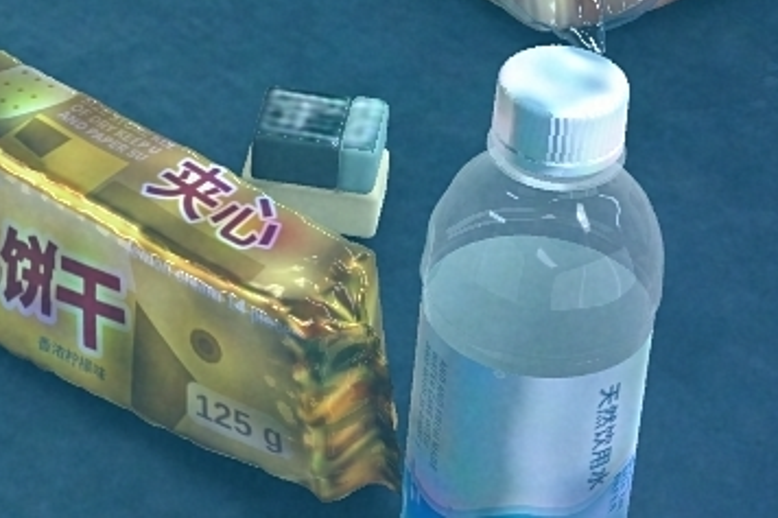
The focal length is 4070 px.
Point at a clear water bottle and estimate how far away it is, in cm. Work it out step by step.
Position in the image: (527, 337)
Opposite edges: (420, 321), (650, 339)
Apparent size = sqrt((650 - 420)**2 + (339 - 321)**2) = 231 px
True size ~ 5.5 cm
Distance = focal length * true size / apparent size = 4070 * 5.5 / 231 = 96.9 cm
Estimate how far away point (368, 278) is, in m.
1.08
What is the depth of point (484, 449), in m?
0.98
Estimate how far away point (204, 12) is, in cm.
127.1
